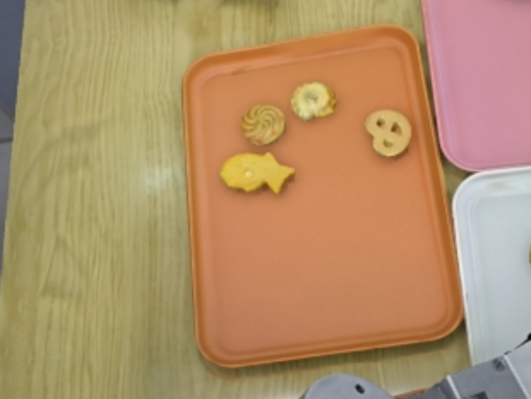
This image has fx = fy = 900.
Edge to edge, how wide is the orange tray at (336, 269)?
~21.9 cm.
